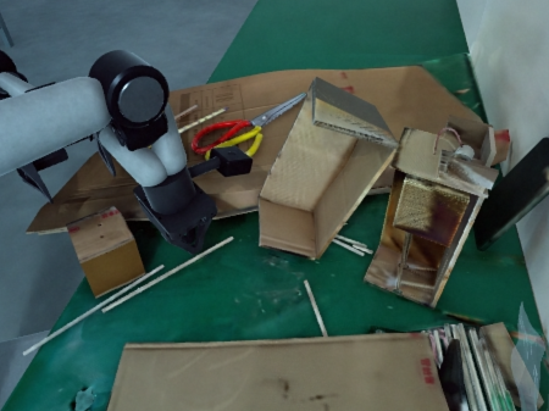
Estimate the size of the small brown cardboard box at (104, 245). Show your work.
True size: about 10.6 cm
Opposite edges: (91, 214), (122, 286)
Size in the image = sqrt((122 - 91)^2 + (286 - 214)^2) = 78 px
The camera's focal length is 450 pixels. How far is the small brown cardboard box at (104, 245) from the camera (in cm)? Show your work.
Depth = focal length * true size / size in the image = 450 * 10.6 / 78 = 61.2 cm
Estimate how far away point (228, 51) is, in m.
1.15
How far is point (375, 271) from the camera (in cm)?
59.1
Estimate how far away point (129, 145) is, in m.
0.48
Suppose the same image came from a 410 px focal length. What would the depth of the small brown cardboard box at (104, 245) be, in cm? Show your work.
Depth = focal length * true size / size in the image = 410 * 10.6 / 78 = 55.7 cm
